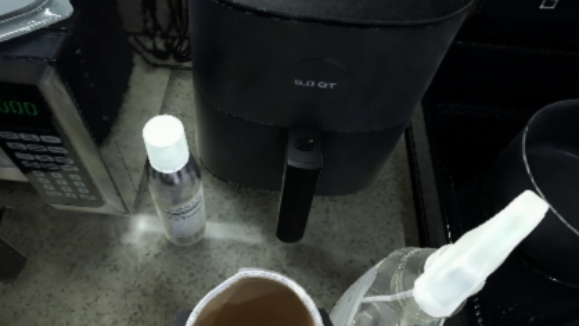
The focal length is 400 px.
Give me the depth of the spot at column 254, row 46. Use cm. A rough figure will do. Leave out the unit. 33
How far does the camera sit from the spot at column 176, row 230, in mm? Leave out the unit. 444
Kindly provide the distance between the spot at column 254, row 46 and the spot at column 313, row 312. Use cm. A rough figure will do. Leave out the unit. 24
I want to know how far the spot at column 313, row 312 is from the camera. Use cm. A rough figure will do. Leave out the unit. 13
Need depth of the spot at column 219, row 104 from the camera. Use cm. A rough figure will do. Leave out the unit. 40
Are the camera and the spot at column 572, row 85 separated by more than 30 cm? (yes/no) yes
